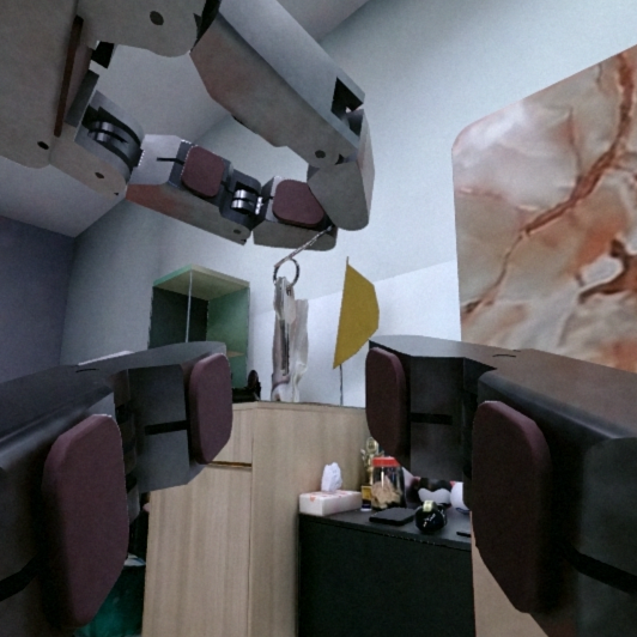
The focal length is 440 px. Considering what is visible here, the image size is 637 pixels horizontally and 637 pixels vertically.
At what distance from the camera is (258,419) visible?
1.279m

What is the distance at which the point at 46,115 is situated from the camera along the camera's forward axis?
20.0 cm

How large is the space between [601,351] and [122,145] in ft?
1.198

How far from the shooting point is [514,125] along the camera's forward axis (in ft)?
1.495

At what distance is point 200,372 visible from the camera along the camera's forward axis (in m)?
0.118

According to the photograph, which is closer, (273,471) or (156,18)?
(156,18)

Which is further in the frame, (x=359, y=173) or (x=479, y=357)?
(x=359, y=173)

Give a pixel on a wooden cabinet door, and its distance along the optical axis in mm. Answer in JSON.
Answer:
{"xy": [198, 583], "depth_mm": 1302}

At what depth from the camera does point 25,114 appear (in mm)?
201

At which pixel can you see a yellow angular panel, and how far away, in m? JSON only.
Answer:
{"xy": [358, 295], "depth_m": 1.749}

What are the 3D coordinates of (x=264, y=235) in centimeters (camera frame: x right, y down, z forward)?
(-3.4, -5.1, 27.2)

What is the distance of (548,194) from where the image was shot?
414 millimetres

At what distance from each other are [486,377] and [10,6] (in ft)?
0.655

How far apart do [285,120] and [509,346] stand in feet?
0.977

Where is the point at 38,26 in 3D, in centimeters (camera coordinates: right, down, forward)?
(-10.3, -10.7, 16.1)

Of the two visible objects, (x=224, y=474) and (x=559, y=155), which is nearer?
(x=559, y=155)

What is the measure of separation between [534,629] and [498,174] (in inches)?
15.58

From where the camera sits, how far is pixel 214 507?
1330 mm

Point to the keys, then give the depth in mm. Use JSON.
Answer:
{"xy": [283, 287], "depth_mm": 222}

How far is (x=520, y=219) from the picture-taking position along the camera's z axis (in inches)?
16.70
